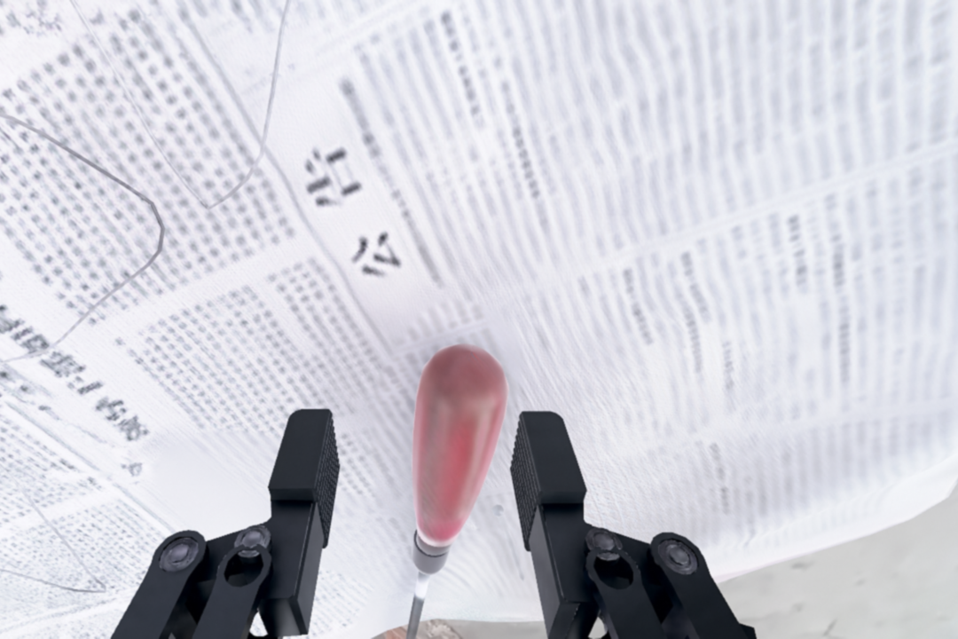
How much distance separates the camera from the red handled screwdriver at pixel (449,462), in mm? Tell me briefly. Maybe 124 millimeters.
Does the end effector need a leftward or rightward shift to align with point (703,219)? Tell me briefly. Hmm, right.
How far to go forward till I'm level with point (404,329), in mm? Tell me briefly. Estimated 45 millimeters.
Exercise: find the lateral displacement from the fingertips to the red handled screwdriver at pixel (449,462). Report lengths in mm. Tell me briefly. Probably 7 millimeters to the right.
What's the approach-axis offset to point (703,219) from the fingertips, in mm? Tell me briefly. Looks like 45 millimeters.
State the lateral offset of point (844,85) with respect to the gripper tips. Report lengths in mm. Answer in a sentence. I'd say 86 millimeters to the right.
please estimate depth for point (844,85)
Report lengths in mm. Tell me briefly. Around 97 millimeters.
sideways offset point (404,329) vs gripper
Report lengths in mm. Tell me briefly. Estimate: 5 millimeters to the left.
